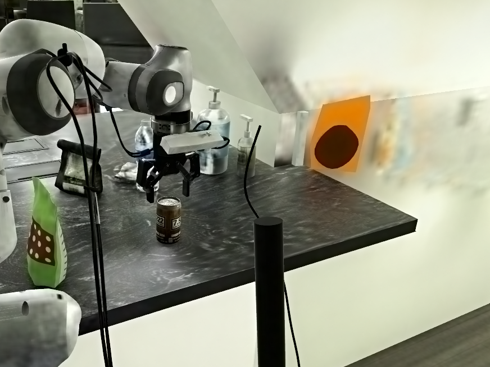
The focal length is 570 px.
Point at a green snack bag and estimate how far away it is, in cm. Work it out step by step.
Location: (41, 264)
Endpoints: (46, 189), (46, 286)
Apparent span = 286 − 189 = 97 px
Actual span ≈ 20.5 cm
Distance from the camera = focal length × actual span ÷ apparent span = 570 × 20.5 ÷ 97 = 120.5 cm
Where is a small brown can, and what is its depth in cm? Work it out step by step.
Location: (163, 228)
Endpoints: (168, 196), (168, 244)
Apparent span = 244 − 196 = 48 px
Actual span ≈ 11.5 cm
Distance from the camera = focal length × actual span ÷ apparent span = 570 × 11.5 ÷ 48 = 136.6 cm
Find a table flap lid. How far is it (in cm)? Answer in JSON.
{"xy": [45, 170], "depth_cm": 175.2}
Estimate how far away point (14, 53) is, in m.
0.801
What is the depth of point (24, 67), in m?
0.722
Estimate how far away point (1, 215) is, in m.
0.721
